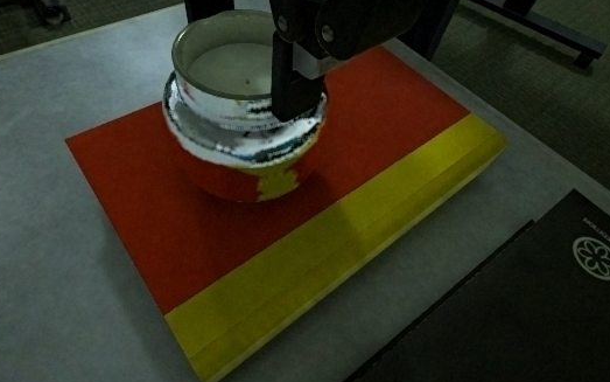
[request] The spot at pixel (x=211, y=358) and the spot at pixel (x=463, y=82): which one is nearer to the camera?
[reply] the spot at pixel (x=211, y=358)
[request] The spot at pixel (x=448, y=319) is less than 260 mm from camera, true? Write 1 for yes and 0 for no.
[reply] 1
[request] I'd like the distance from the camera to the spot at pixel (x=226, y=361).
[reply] 159 mm
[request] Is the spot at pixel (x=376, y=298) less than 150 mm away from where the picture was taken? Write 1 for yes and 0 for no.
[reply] 0
